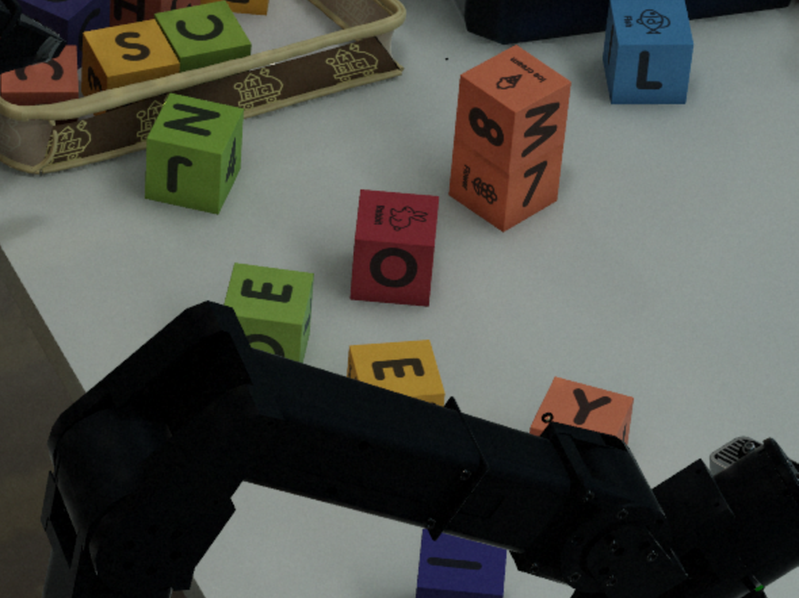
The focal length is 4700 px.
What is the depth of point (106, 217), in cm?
297.8
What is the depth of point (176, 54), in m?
3.023
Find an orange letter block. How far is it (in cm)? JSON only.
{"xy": [508, 114], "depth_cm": 291.3}
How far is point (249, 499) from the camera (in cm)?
278.9
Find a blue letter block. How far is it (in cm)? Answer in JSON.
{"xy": [661, 62], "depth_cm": 305.2}
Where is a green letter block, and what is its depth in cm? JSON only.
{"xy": [191, 142], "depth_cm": 295.5}
